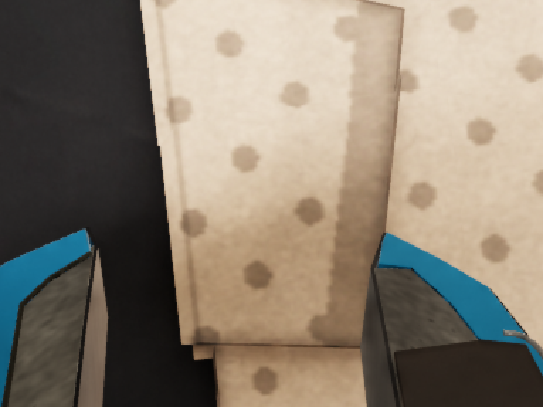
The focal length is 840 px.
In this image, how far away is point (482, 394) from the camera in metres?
0.123

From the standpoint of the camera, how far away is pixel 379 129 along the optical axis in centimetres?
25.5

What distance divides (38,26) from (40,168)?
45mm

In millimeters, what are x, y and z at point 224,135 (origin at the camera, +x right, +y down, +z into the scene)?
(-14, -21, 258)

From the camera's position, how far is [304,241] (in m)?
0.258

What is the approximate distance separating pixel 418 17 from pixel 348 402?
0.120 m

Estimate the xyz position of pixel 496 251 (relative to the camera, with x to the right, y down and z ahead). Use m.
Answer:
(0.069, 0.015, 0.259)

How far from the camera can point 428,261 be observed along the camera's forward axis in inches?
6.12

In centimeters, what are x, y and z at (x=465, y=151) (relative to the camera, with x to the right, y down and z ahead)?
(5.9, -1.6, 25.9)

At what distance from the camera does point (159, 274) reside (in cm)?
26.9

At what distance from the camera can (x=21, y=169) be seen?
27.0 centimetres

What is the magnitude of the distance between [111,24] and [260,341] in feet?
0.361

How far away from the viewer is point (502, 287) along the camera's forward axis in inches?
10.22

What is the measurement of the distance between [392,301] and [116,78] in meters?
0.152

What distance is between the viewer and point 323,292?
258 mm

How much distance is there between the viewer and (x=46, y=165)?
0.269m
